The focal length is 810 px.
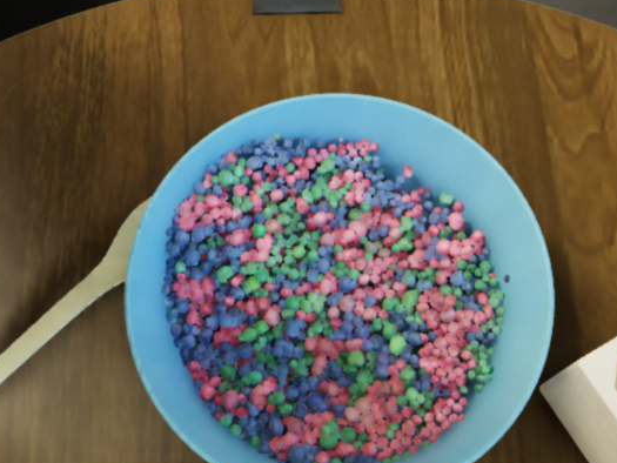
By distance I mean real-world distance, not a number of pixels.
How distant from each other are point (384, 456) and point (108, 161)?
0.690 ft

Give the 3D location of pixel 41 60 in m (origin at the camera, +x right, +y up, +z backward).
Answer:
(-0.148, 0.095, -0.450)

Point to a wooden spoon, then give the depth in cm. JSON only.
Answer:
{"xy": [81, 293], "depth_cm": 39.2}

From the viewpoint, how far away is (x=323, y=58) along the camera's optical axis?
0.447m

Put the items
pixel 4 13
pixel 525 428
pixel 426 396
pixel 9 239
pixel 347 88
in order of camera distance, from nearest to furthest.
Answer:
pixel 426 396 < pixel 525 428 < pixel 9 239 < pixel 347 88 < pixel 4 13

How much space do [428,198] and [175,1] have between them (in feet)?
0.632

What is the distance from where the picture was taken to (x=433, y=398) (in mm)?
340

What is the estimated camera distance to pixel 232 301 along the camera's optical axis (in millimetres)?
357

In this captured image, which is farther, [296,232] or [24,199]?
[24,199]

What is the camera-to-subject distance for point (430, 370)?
34.3 centimetres

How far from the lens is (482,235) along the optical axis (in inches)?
14.36

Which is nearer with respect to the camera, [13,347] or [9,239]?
[13,347]

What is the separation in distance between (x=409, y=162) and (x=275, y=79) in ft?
0.342

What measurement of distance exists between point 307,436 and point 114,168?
0.180m

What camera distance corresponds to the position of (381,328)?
357 mm

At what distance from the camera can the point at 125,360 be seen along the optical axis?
39.2 centimetres

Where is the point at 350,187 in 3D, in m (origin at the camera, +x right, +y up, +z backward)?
(0.019, 0.020, -0.374)

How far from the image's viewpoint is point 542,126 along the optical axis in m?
0.432
